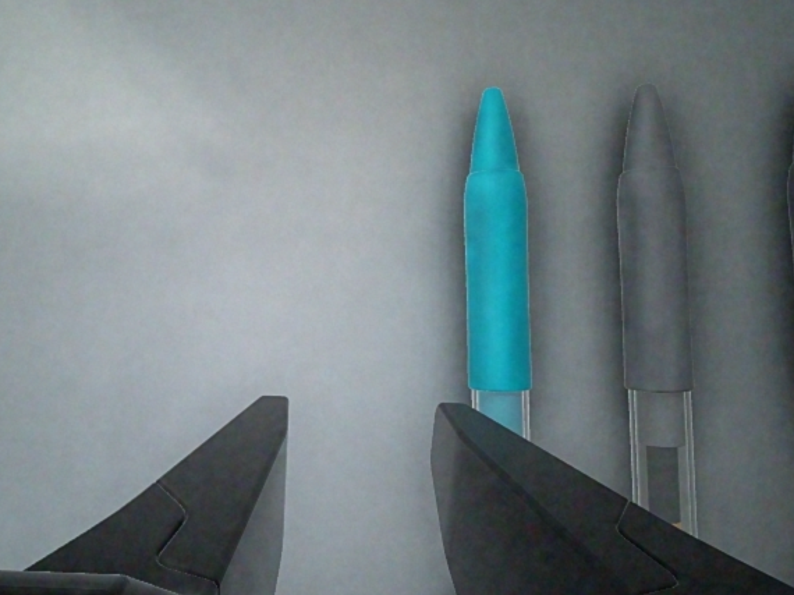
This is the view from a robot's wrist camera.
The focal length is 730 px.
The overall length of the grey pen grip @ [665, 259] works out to 5.8 cm.
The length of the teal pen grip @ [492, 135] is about 5.7 cm.
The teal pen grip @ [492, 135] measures 1.1 cm across.
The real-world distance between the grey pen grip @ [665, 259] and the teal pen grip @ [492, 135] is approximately 3.8 cm.
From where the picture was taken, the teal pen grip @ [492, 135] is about 13.7 cm away.
